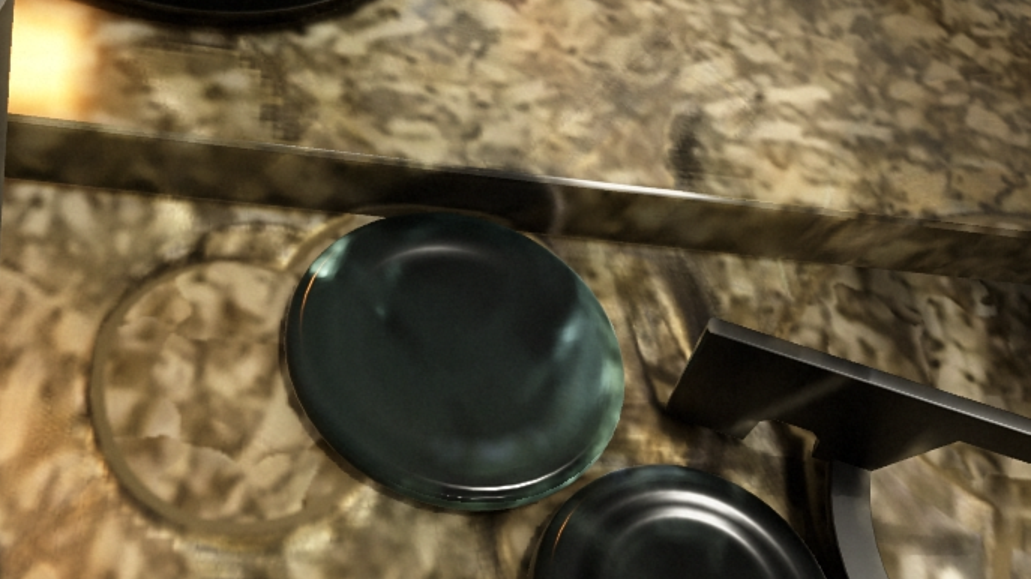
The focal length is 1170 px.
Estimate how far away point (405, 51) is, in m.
0.327
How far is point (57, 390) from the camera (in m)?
0.274
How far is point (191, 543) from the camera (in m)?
0.262
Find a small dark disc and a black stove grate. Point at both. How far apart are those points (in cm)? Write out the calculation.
Small dark disc: pixel (417, 407), depth ≈ 28.8 cm
Black stove grate: pixel (721, 372), depth ≈ 28.9 cm
Gap across the image ≈ 7.5 cm
Depth gap = 28.9 − 28.8 = 0.1 cm
Total distance = √(gap across the image² + depth gap²) = √(7.5² + 0.1²) = 7.5 cm
